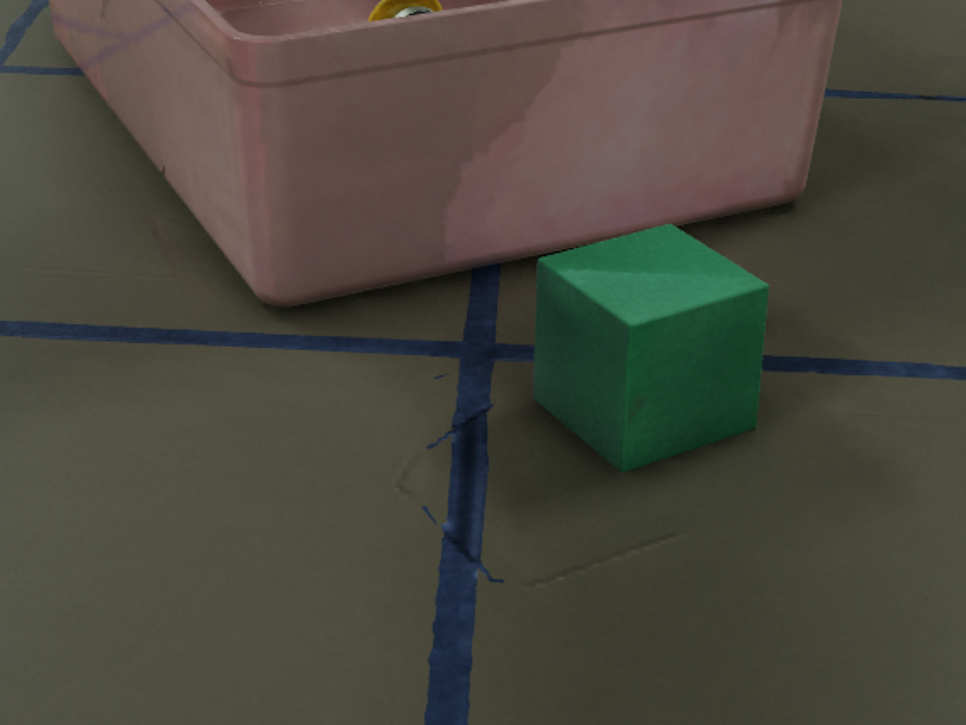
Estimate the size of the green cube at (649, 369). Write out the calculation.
Actual size: about 7.5 cm
Endpoints: (647, 465), (654, 227)
Size in pixels = sqrt((654 - 647)^2 + (465 - 227)^2) = 238 px
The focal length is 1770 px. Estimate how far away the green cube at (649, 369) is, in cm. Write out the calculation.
Distance = focal length * actual size / size in pixels = 1770 * 7.5 / 238 = 55.8 cm
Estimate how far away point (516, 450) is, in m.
0.529
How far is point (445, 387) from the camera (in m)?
0.562
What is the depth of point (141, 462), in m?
0.525
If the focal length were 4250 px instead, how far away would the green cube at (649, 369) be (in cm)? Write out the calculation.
Distance = focal length * actual size / size in pixels = 4250 * 7.5 / 238 = 133.9 cm
